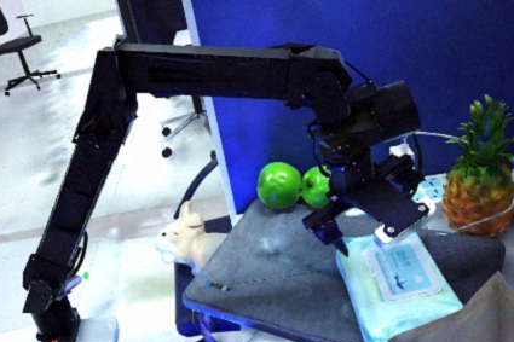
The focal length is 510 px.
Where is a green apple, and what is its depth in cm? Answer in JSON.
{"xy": [270, 189], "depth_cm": 88.7}
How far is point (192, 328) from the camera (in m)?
1.197
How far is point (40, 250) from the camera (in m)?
0.696
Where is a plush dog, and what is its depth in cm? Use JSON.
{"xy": [177, 233], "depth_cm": 132.9}
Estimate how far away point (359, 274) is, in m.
0.710
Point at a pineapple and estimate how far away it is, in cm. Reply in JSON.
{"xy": [483, 197], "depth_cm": 74.1}
